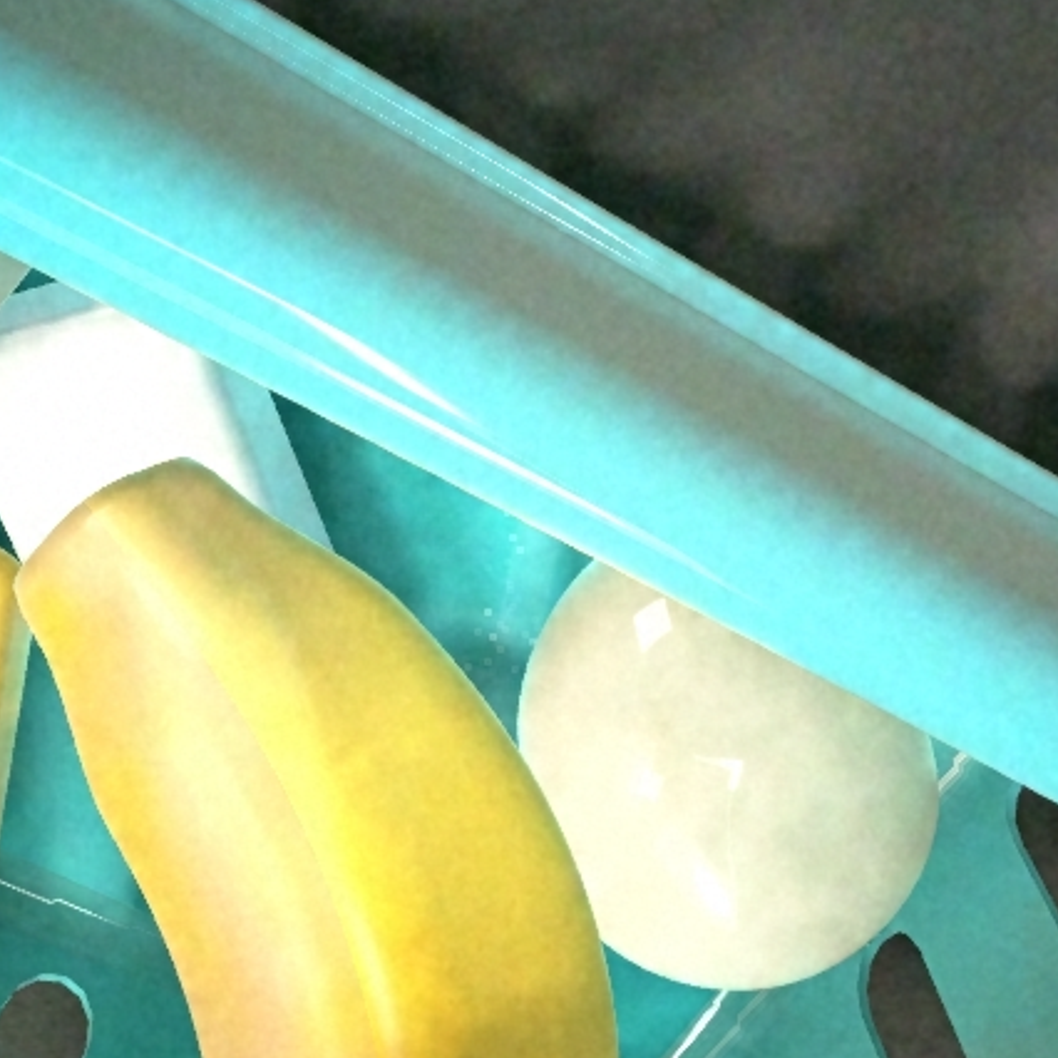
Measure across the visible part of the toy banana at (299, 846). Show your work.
True span ≈ 2.7 cm
Edge pixels: (146, 901), (528, 766)
Span in the image = √((528 − 146)² + (901 − 766)²) = 405 px
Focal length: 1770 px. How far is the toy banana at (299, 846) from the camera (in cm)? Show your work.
Depth = focal length × true span / span in the image = 1770 × 2.7 / 405 = 11.8 cm
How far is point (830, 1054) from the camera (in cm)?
24.1
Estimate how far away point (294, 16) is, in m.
0.19
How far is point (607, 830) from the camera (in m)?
0.19
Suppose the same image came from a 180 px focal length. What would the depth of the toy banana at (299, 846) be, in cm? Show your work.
Depth = focal length × true span / span in the image = 180 × 2.7 / 405 = 1.2 cm
